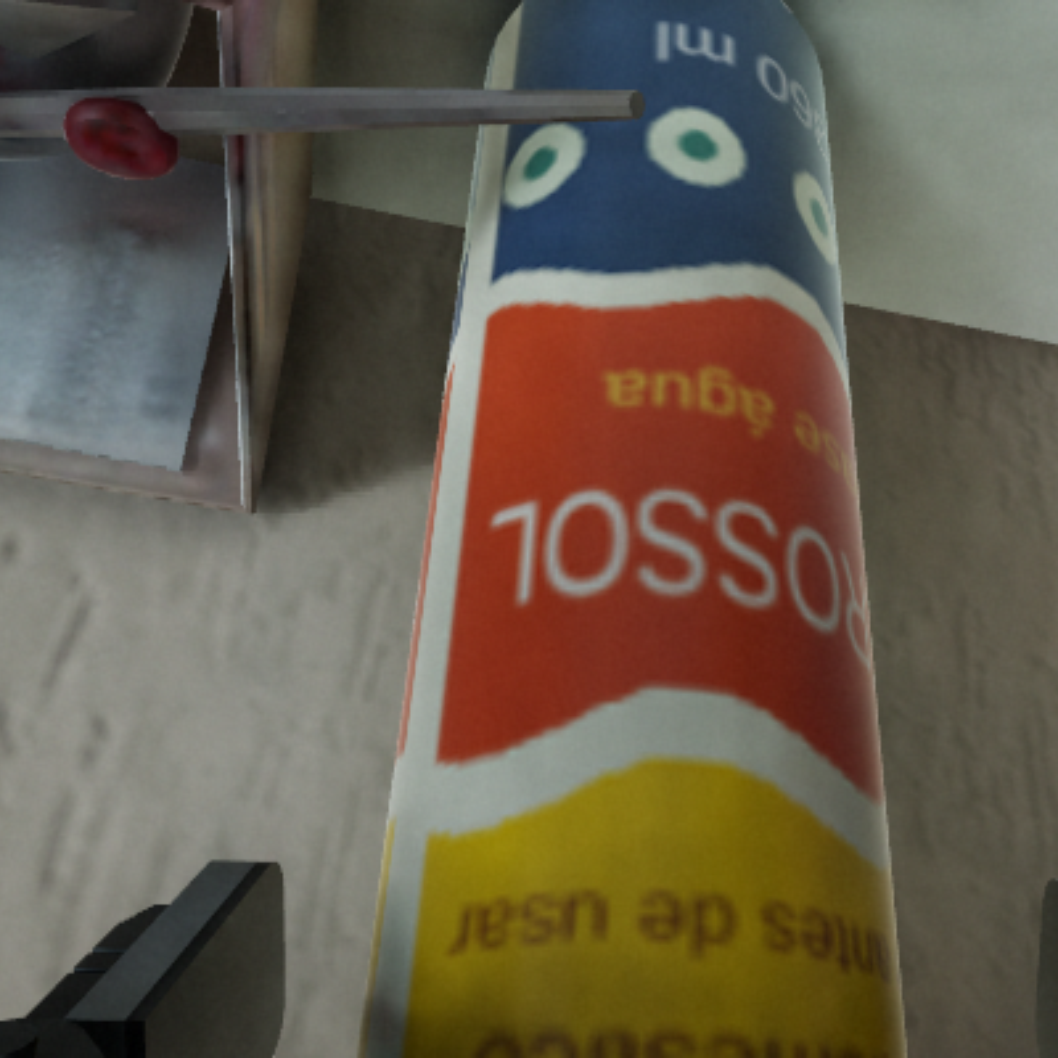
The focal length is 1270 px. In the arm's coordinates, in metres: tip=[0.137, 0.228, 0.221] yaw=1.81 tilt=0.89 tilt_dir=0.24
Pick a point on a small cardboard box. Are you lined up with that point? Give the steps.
Small cardboard box: pixel (212, 472)
Going straight down, the gripper lands at: (681, 126)
Error right in the image: about -0.074 m
Error up in the image: about -0.021 m
Image right, in the arm's axes = (cos(yaw), sin(yaw)) = (cos(1.81), sin(1.81)) = (-0.237, 0.972)
Image up, in the arm's axes = (-sin(yaw), cos(yaw)) = (-0.972, -0.237)
Move = error right * image right + error up * image up = -0.074 * (-0.237, 0.972) + (-0.021) * (-0.972, -0.237) = (0.038, -0.067) m
New position = tip + move = (0.137, 0.228) + (0.038, -0.067) = (0.175, 0.161) m
Length of the move = sqrt(0.038^2 + (-0.067)^2) = 0.077 m
Lined up (within 0.02 m)? 0.077 >= 0.02, so no
